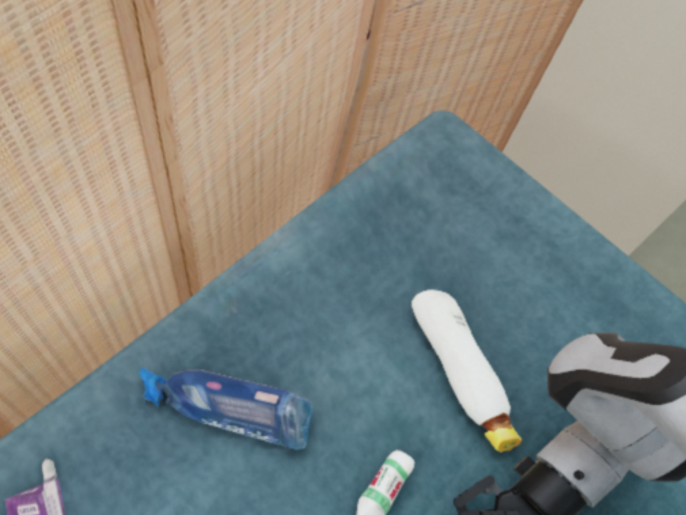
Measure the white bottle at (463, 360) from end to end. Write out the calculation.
Actual size ~ 22.6 cm
Endpoints: (426, 290), (498, 427)
Size in the image = sqrt((498 - 426)**2 + (427 - 290)**2) = 155 px
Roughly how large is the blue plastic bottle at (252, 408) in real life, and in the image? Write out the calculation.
Actual size ~ 22.7 cm
Endpoints: (157, 381), (309, 425)
Size in the image = sqrt((309 - 157)**2 + (425 - 381)**2) = 158 px
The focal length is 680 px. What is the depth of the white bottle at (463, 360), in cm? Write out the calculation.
Distance = focal length * actual size / size in the image = 680 * 22.6 / 155 = 99.1 cm
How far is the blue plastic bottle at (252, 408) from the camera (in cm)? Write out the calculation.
Distance = focal length * actual size / size in the image = 680 * 22.7 / 158 = 97.7 cm
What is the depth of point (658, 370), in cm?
60.5
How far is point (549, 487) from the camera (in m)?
0.828
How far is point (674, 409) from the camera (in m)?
0.574
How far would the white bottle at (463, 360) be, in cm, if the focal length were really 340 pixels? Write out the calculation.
Distance = focal length * actual size / size in the image = 340 * 22.6 / 155 = 49.6 cm
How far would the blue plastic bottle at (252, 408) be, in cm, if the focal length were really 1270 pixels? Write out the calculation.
Distance = focal length * actual size / size in the image = 1270 * 22.7 / 158 = 182.5 cm
